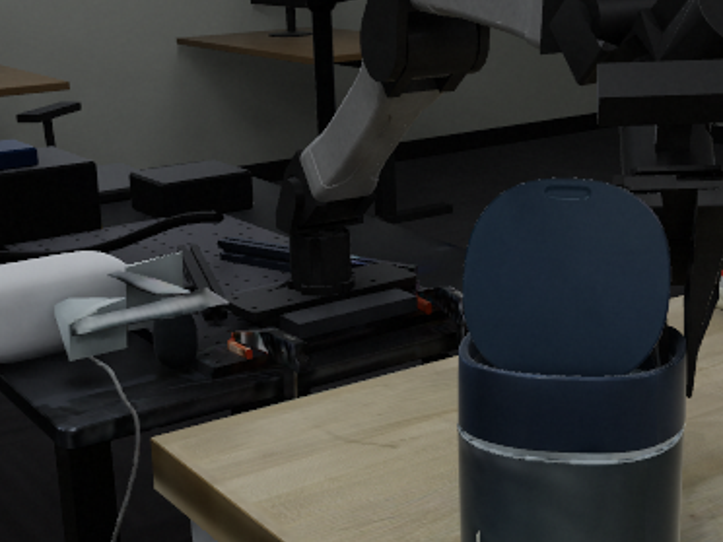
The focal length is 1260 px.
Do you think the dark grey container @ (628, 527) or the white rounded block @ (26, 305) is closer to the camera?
The dark grey container.
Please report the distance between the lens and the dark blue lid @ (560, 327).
0.686 meters.
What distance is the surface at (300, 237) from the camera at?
1.273 meters.
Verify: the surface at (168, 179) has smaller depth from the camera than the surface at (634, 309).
Nope.
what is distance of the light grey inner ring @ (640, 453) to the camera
0.684 meters.
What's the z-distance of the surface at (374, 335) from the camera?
1.267 meters.
